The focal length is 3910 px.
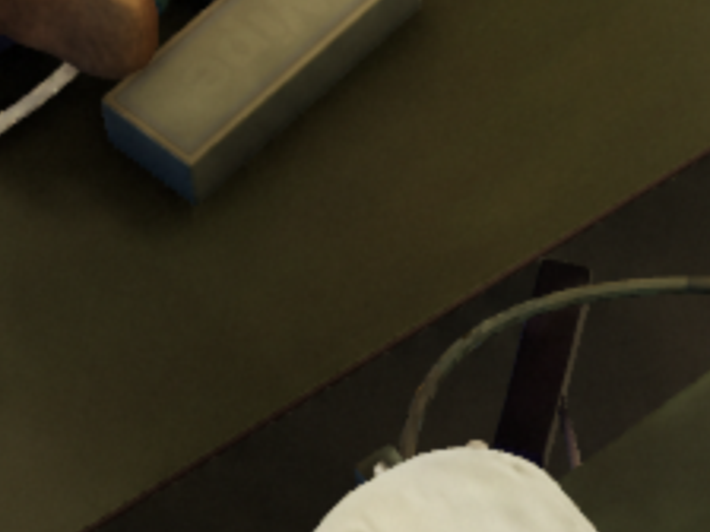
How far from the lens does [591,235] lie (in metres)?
2.345

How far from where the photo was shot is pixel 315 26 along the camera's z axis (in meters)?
1.493

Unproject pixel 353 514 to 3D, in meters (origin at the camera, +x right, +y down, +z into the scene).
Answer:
(0.000, 0.066, 1.037)

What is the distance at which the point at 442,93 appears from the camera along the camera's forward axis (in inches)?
59.30

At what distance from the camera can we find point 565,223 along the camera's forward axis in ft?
4.819

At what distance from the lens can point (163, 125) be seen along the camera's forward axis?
147.3 centimetres

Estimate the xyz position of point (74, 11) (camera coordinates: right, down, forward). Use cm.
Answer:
(-10.5, -9.5, 146.8)

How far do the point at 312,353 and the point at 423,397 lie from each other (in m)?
0.108

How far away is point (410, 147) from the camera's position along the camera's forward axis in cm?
149.3

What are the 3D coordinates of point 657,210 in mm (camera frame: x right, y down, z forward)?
(182, -33, 2352)

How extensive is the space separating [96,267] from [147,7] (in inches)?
3.91

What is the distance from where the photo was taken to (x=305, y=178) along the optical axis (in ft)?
4.883

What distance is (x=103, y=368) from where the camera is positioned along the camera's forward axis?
144.7cm

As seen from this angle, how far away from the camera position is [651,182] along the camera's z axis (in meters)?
1.477
